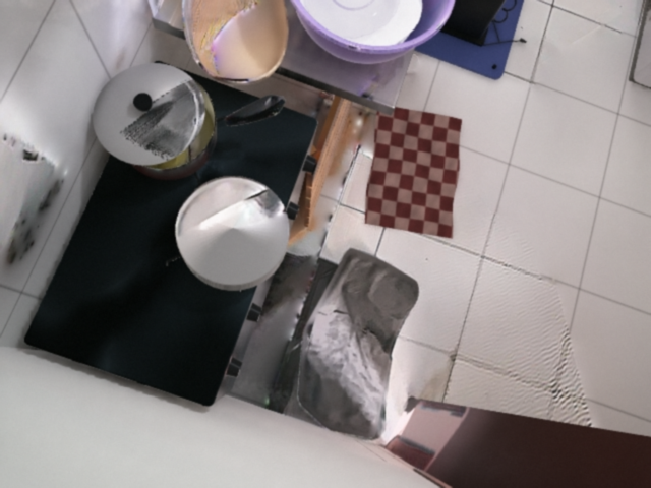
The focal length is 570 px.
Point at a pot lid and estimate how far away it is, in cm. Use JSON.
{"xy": [146, 98], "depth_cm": 97.4}
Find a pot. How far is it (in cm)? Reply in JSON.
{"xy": [249, 243], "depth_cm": 98.9}
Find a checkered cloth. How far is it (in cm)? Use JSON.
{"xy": [412, 185], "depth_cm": 209.3}
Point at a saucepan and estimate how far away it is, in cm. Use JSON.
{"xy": [156, 174], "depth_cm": 102.1}
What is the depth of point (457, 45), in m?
2.229
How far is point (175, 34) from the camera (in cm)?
114.4
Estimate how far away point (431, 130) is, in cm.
215.5
